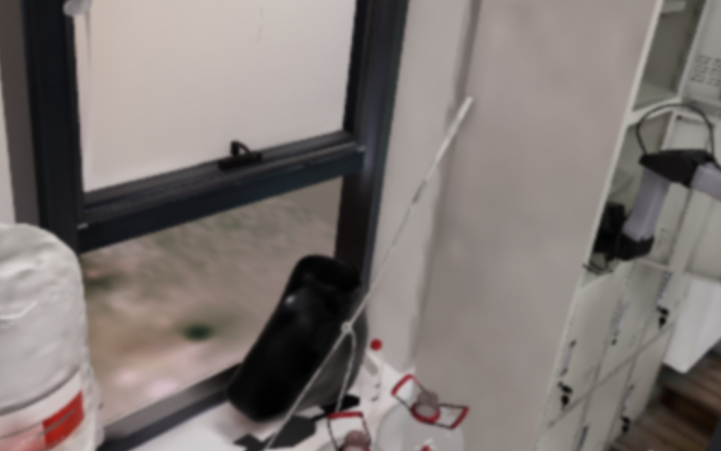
Query: how far away is point (4, 373) from the camera in this shot
Result: 0.95 metres.
Query: how far away is point (68, 317) from the camera in this shot
Result: 1.00 metres.
Query: how far away is point (17, 448) from the camera in this shot
Result: 1.01 metres.
